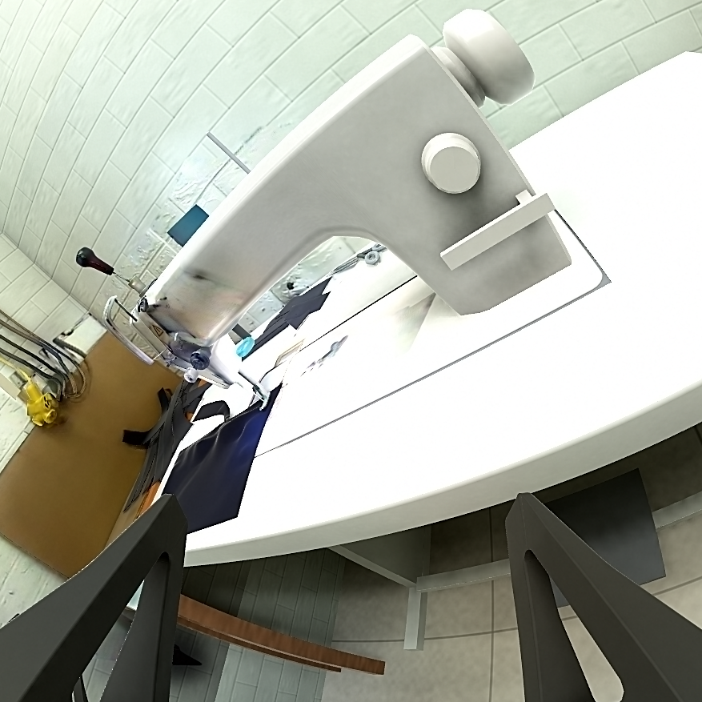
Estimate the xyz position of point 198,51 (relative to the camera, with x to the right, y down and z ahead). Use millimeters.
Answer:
(-251, -508, 517)

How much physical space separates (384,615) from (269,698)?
413 mm

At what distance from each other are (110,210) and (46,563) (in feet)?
2.486

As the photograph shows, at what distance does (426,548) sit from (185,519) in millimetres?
1112

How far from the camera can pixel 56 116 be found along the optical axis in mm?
586

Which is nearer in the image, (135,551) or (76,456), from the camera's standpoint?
(135,551)

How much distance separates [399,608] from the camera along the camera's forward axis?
97.4 centimetres

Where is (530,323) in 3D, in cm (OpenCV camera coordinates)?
(13.7, -2.2, 28.9)

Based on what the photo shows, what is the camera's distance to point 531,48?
0.456m

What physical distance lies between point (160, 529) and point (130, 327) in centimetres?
103.7

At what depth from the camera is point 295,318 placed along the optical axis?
0.696 m

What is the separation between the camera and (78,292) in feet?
2.941

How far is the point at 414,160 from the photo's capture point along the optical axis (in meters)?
0.267

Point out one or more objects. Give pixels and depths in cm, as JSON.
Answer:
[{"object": "white sewing machine", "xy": [233, 256], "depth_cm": 34.5}, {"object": "dark blue fabric panel", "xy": [201, 483], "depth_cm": 51.3}]

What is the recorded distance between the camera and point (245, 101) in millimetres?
575

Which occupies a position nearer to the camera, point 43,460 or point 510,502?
point 43,460

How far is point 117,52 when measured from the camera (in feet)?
1.669

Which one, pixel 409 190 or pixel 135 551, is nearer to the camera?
pixel 135 551
